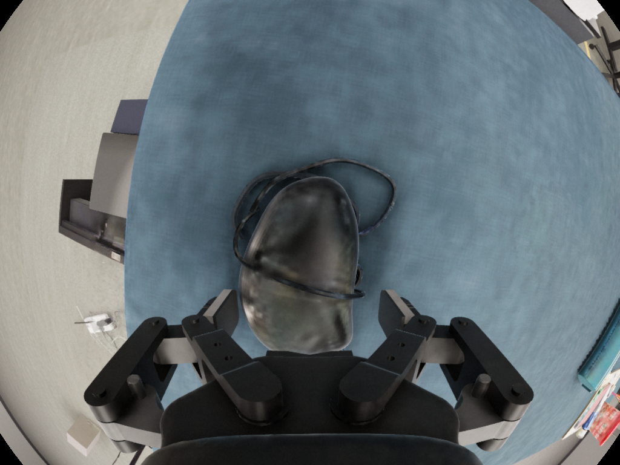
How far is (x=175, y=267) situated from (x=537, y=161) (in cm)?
30.4

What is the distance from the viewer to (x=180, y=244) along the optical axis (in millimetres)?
157

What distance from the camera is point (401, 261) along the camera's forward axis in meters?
0.162

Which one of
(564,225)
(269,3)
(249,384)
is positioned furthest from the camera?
(564,225)

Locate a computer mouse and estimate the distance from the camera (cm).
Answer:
(295, 249), 12.3 cm

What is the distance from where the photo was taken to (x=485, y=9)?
0.128 m

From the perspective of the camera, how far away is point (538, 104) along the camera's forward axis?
14.3cm

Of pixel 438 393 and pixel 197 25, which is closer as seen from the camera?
pixel 197 25

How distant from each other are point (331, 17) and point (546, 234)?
0.837 ft

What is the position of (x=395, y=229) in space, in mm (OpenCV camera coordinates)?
(55, -2, 158)

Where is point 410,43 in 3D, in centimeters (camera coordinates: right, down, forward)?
(7.2, -13.5, 13.7)

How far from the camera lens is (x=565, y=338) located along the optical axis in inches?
7.36

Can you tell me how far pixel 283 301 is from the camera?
0.127 m

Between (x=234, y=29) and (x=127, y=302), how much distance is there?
0.222 m

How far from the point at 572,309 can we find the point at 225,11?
46.0 cm

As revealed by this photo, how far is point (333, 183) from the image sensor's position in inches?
5.25

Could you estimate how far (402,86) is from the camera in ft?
0.469

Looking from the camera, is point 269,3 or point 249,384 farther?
point 269,3
